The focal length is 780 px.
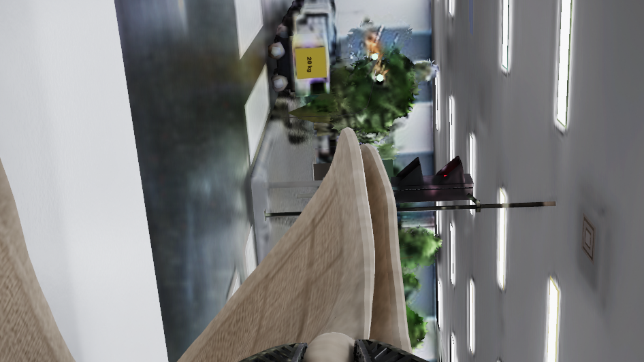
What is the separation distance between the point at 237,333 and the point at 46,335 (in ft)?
0.25

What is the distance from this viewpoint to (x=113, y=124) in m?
0.43

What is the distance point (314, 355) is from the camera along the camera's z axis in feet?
0.53

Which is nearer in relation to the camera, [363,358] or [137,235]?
[363,358]

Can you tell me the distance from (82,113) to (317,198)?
171mm

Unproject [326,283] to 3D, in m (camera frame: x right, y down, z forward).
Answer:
(0.001, 0.029, 0.225)

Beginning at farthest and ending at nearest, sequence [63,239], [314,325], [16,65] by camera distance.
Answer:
[63,239], [16,65], [314,325]

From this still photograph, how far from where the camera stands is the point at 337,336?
16.8cm

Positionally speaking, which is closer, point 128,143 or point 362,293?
point 362,293

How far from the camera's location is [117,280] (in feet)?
1.39

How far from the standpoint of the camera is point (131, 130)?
464 mm

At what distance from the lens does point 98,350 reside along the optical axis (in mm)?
388

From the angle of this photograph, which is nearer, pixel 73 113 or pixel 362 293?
pixel 362 293

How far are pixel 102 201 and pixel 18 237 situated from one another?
0.14m

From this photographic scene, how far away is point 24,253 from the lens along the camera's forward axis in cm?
27.5

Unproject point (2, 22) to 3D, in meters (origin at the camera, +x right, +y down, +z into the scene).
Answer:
(-0.122, -0.061, 0.301)

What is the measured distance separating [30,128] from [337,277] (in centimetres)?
16.8

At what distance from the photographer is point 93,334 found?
1.254ft

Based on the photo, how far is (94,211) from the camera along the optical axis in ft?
1.29

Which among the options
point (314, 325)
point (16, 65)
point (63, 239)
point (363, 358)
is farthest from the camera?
point (63, 239)

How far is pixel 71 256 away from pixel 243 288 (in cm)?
10.8

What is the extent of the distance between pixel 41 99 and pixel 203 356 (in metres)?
0.13

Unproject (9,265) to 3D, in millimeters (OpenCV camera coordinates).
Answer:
(-106, 29, 266)
